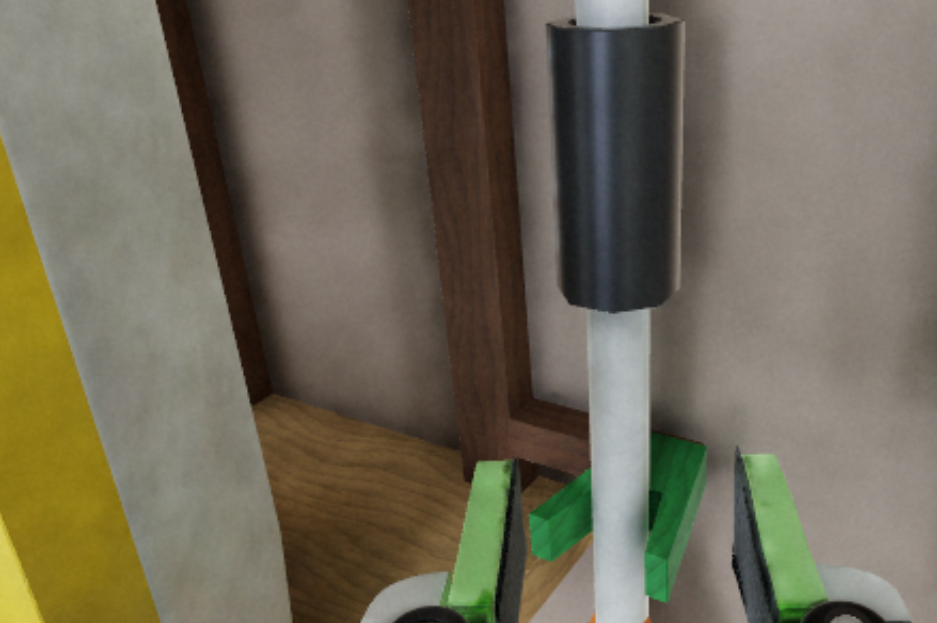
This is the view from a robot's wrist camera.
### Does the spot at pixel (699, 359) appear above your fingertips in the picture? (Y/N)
Y

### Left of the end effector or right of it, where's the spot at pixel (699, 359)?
right

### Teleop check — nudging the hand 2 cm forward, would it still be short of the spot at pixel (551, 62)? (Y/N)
Y

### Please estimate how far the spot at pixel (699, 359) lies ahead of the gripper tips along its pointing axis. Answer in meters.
0.055

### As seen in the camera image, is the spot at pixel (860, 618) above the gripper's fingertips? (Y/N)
N

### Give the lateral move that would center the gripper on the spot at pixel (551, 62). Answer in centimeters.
1.4 left

